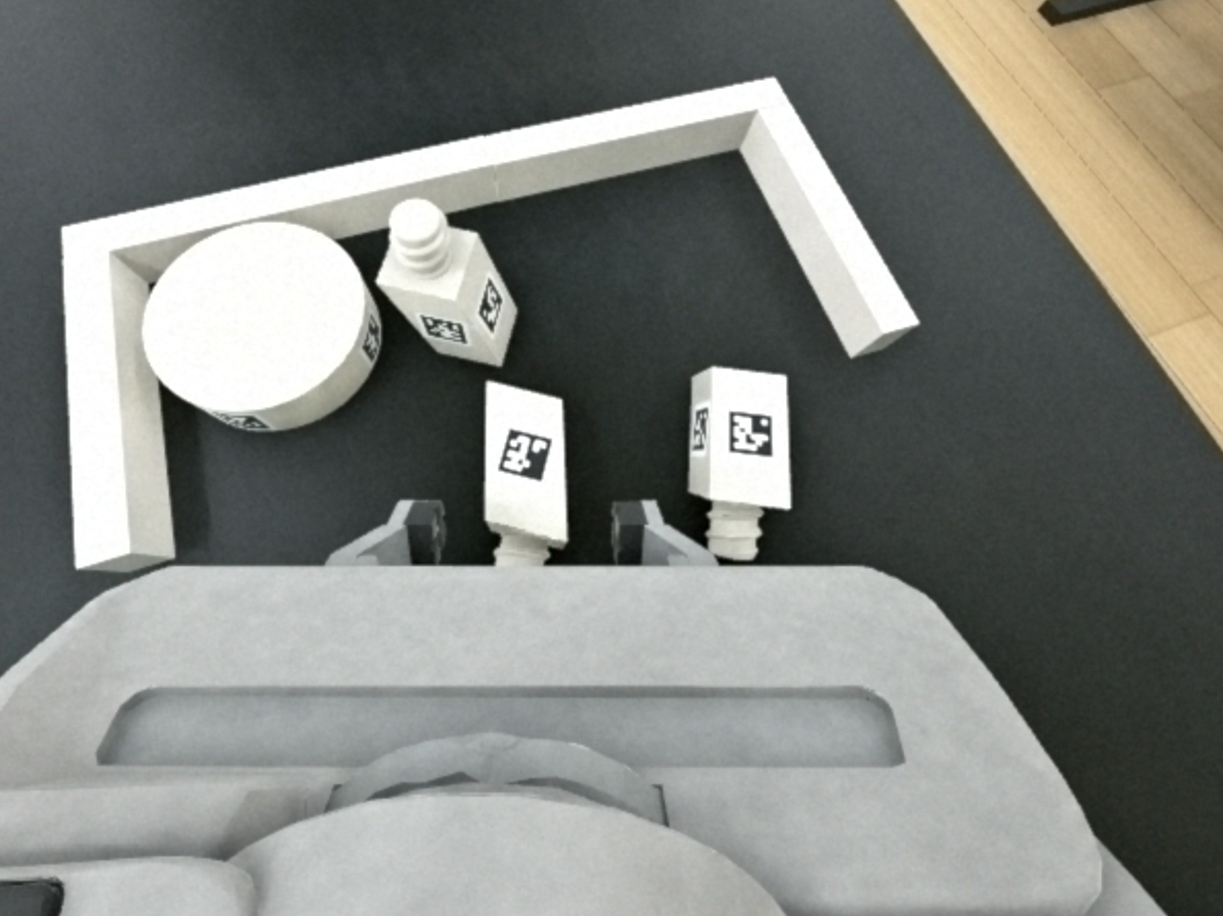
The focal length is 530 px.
gripper aperture needed for the white shallow cylinder, in centimeters?
=> 9.7
